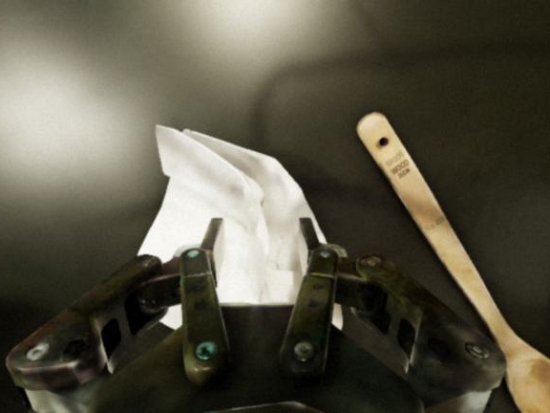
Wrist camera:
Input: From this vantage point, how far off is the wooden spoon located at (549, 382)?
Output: Approx. 252mm
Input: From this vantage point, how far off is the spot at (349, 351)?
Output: Approx. 90mm
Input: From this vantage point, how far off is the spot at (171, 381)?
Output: Approx. 78mm
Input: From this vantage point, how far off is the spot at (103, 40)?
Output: Approx. 189mm
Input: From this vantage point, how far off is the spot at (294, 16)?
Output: Approx. 197mm
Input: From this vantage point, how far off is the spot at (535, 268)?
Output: Approx. 242mm
